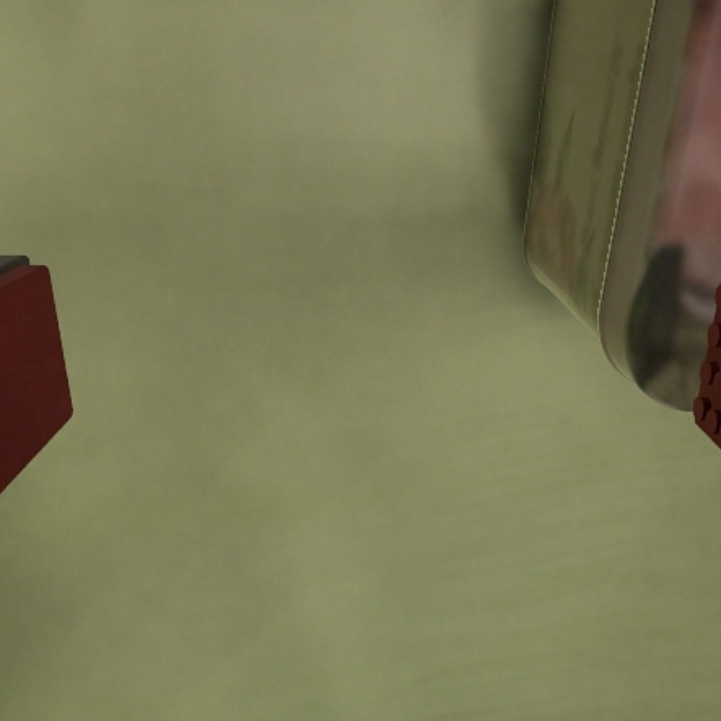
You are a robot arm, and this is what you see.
<question>sideways + vertical offset from gripper axis to pixel (674, 603)</question>
<answer>Right by 108 millimetres, down by 138 millimetres</answer>
<question>what's the in-plane offset to pixel (443, 715) from the tool tip's line</question>
<answer>Right by 28 millimetres, down by 189 millimetres</answer>
<question>How far ahead along the tool axis is pixel (443, 715) from the TCP?</question>
<answer>99 millimetres</answer>
